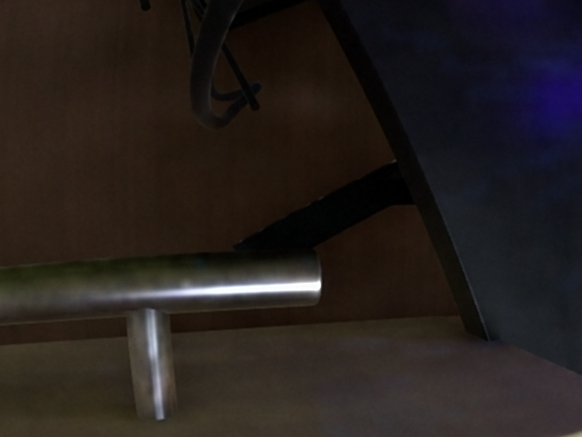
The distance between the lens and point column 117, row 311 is 88 millimetres.
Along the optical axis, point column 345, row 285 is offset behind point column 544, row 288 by 733 millimetres.
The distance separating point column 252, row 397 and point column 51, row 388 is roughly 54 millimetres.
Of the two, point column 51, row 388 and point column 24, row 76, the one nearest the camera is point column 51, row 388.
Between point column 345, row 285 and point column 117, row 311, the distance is 814 millimetres.
